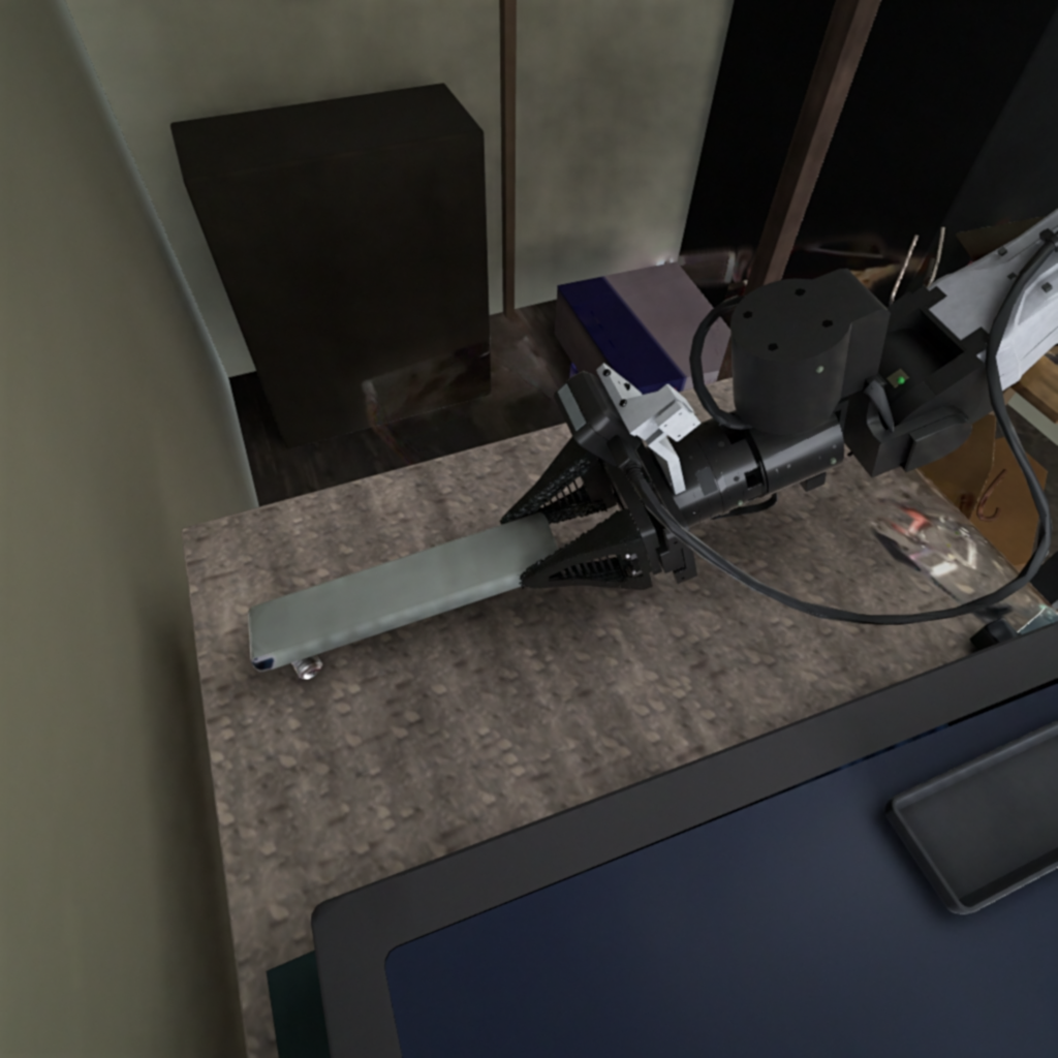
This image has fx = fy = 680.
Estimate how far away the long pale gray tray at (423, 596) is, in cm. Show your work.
Physical size ≈ 19.6 cm
Edges: (250, 641), (554, 540)
Size in the image = sqrt((554 - 250)^2 + (641 - 540)^2) = 320 px
Depth = focal length * physical size / size in the image = 680 * 19.6 / 320 = 41.7 cm
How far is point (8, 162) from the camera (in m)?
0.621
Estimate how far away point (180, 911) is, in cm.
46.5
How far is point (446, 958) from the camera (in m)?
0.269
